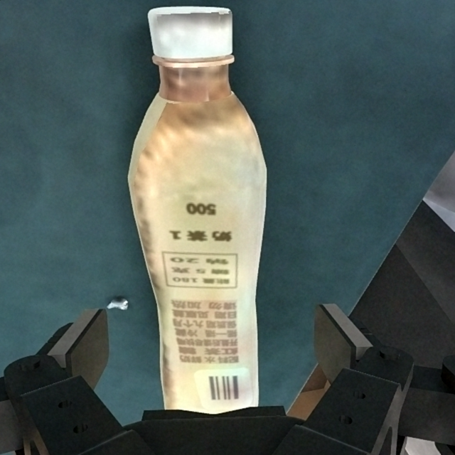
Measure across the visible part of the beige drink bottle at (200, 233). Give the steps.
True size ≈ 5.3 cm
Edge pixels: (138, 233), (262, 233)
Size in the image = 262 - 138 = 124 px
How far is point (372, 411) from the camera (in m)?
0.073
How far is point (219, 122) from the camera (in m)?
0.143
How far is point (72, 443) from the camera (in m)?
0.065
